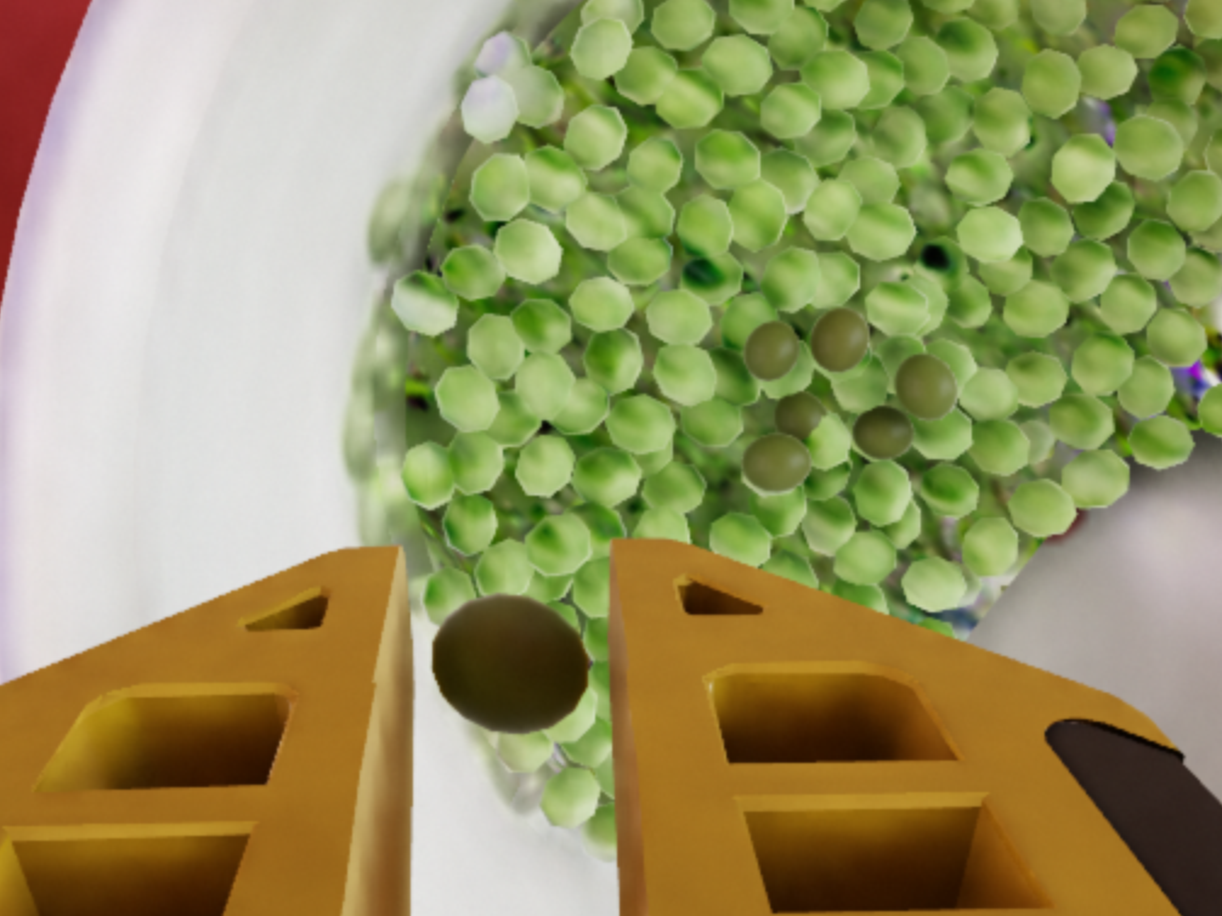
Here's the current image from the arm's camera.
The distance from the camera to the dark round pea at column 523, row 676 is 89 millimetres.
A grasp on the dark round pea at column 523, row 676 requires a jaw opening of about 11 millimetres.
